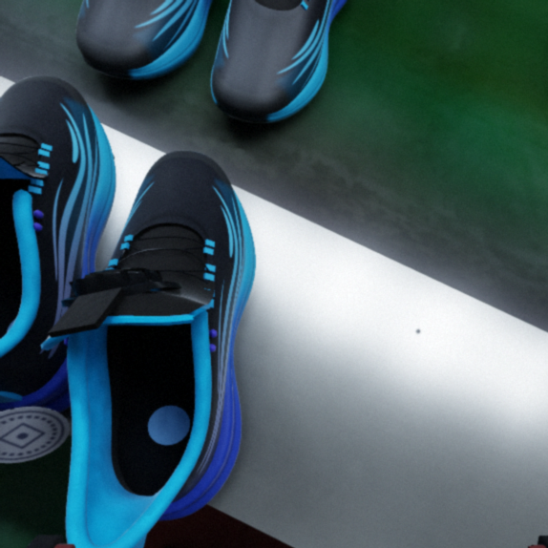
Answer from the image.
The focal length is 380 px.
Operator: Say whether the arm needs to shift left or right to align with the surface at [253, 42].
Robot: Pretty sure it's left.
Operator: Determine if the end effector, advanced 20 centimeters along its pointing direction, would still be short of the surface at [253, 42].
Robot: yes
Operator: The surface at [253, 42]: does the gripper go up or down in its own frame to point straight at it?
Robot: In the gripper's own frame, the vertical direction toward the surface at [253, 42] is up.
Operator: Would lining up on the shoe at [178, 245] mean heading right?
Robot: no
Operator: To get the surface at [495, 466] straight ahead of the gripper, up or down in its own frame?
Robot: To aim directly at the surface at [495, 466], the end effector must shift, in its own frame, down.
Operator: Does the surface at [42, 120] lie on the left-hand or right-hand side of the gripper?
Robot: Looks like left.
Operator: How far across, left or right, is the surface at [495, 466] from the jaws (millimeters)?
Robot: 149 millimeters to the right to line up with the surface at [495, 466].
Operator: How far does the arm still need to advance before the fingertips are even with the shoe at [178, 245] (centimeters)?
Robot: The shoe at [178, 245]: 17.3 centimeters.
